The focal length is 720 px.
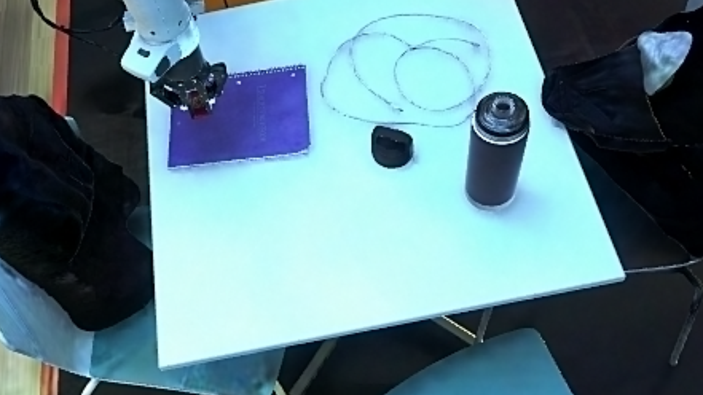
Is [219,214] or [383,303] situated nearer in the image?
[383,303]

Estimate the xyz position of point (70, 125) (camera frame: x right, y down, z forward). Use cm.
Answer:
(-54.0, -14.0, 136.4)

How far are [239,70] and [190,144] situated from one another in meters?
0.20

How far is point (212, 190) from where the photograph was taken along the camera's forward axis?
1292 mm

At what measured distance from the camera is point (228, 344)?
114.0 cm

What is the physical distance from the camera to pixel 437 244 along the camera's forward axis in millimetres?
1200

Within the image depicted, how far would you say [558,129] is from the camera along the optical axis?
129.5cm

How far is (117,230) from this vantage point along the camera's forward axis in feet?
4.80

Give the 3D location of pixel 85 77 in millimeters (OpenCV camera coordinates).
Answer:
(-912, -412, 2432)

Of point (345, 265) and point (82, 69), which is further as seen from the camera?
point (82, 69)

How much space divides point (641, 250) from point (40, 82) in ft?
6.52

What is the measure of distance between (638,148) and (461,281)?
386 millimetres

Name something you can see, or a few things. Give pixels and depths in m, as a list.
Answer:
- dark bottle (502, 168): 1.106 m
- black jacket (77, 198): 1.281 m
- chair (56, 341): 1.342 m

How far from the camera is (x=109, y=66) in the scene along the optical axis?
2.45m

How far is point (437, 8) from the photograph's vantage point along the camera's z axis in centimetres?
146.6

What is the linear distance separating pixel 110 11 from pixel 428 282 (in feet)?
6.24

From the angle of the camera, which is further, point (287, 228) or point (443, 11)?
point (443, 11)

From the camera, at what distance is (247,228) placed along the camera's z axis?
4.088ft
